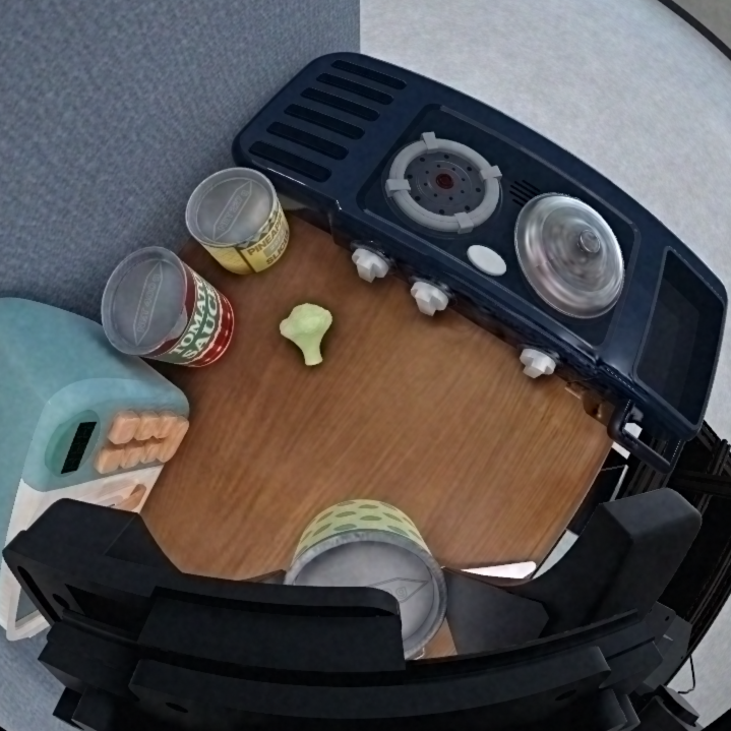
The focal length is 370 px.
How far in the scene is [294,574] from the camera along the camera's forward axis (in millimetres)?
125

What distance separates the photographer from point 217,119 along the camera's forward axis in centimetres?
22.7

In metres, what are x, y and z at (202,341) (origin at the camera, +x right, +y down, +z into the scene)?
(-0.105, -0.015, 0.226)

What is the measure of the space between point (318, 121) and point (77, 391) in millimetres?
247

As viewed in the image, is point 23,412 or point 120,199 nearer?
point 23,412

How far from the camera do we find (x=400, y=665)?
2.9 cm

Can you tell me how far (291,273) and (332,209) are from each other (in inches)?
2.42

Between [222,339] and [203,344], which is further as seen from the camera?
[222,339]

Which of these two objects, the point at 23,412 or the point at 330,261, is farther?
the point at 330,261

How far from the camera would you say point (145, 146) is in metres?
0.187

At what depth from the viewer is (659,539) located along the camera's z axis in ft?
0.136

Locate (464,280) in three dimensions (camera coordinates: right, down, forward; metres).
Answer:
(0.064, -0.055, 0.232)

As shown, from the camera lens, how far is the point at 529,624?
0.212 ft

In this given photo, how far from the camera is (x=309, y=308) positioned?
0.804 feet

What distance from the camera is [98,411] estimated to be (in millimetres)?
142

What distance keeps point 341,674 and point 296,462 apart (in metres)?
0.240

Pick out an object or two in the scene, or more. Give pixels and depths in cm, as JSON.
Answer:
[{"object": "silver pot lid", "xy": [570, 265], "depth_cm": 21.0}, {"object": "white stove button", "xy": [475, 254], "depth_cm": 23.2}]
